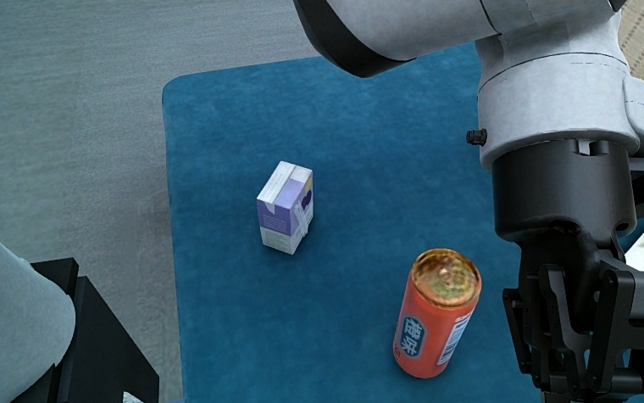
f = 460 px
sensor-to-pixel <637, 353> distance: 21.4 cm
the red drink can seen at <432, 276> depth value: 36.3 cm
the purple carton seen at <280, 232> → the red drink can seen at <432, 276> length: 20.7 cm
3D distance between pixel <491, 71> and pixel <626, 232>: 12.1 cm
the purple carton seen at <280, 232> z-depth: 51.9 cm
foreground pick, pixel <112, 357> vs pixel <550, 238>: Pixel <550, 238>
